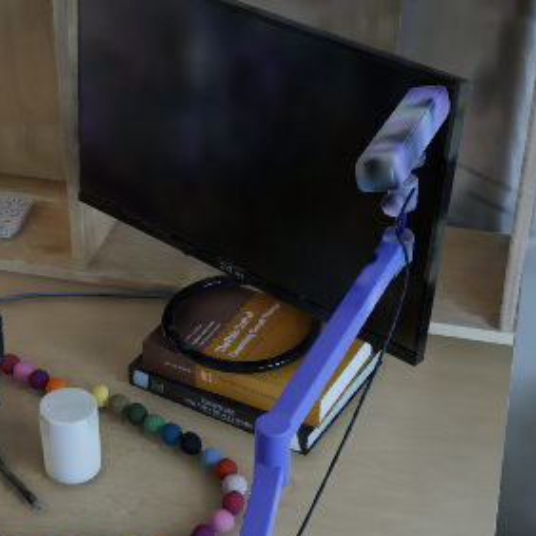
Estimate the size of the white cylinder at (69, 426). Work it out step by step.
Actual size: about 10.9 cm
Edges: (65, 388), (76, 482)
Size in pixels = sqrt((76 - 65)^2 + (482 - 388)^2) = 95 px
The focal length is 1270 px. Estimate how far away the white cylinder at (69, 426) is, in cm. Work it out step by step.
Depth = focal length * actual size / size in pixels = 1270 * 10.9 / 95 = 145.7 cm
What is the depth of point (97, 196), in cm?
162.1
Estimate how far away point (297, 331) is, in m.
1.570
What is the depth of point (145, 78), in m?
1.480
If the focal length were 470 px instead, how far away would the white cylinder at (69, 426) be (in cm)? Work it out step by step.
Depth = focal length * actual size / size in pixels = 470 * 10.9 / 95 = 53.9 cm
